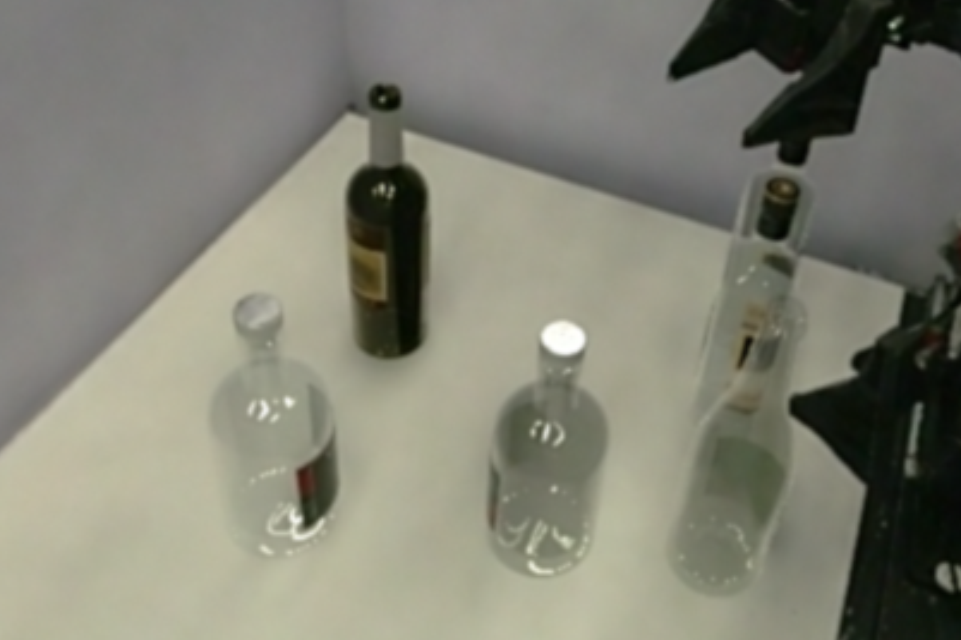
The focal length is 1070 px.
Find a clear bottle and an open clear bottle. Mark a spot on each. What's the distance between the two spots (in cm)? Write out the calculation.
Clear bottle: at (264, 418), depth ≈ 77.2 cm
Open clear bottle: at (722, 533), depth ≈ 80.9 cm
Difference in the image plane ≈ 34.9 cm
Depth difference = 80.9 - 77.2 = 3.7 cm
Total distance = √(difference in the image plane² + depth difference²) = √(34.9² + 3.7²) = 35.1 cm
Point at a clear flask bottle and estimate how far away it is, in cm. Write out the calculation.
Pixel: (530, 444)
Edges: (489, 460), (606, 472)
Size in the image = √((606 - 489)² + (472 - 460)²) = 118 px
Physical size ≈ 8.9 cm
Depth = focal length × physical size / size in the image = 1070 × 8.9 / 118 = 80.7 cm
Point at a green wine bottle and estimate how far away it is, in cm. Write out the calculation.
Pixel: (399, 286)
Edges: (345, 221), (430, 221)
Size in the image = 430 - 345 = 85 px
Physical size ≈ 7.4 cm
Depth = focal length × physical size / size in the image = 1070 × 7.4 / 85 = 93.2 cm
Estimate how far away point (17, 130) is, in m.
0.831
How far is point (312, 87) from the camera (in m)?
1.263
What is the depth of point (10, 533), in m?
0.850
